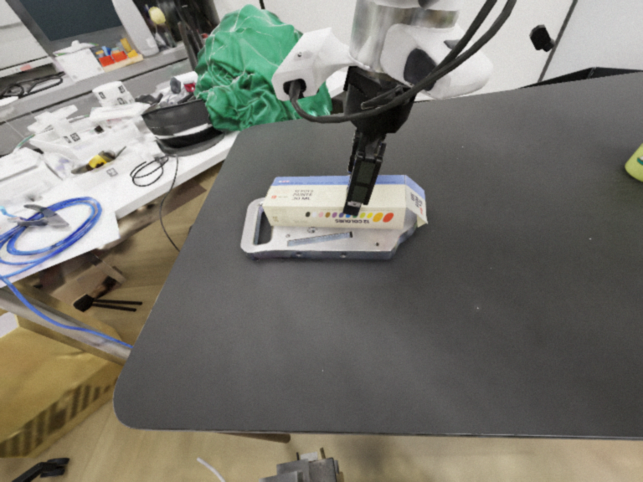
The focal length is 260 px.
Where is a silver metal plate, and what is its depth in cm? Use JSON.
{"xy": [302, 246], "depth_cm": 37.3}
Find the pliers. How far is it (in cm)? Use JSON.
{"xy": [54, 221], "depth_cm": 56.2}
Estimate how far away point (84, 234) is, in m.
0.541
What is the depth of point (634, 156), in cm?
39.4
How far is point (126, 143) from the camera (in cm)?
83.2
